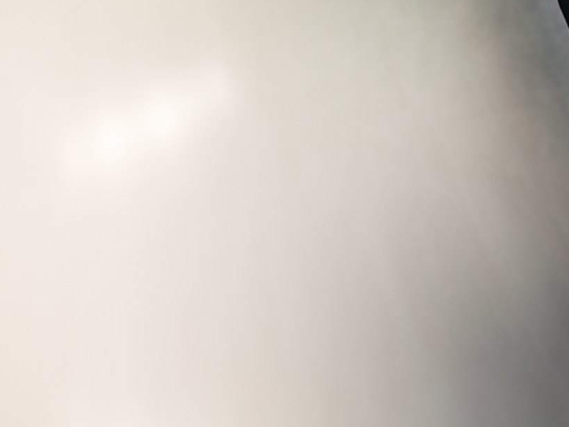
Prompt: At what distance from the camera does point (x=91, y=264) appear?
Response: roughly 41 millimetres

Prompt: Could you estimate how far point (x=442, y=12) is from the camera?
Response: roughly 43 millimetres

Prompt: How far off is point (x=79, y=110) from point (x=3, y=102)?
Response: roughly 4 millimetres

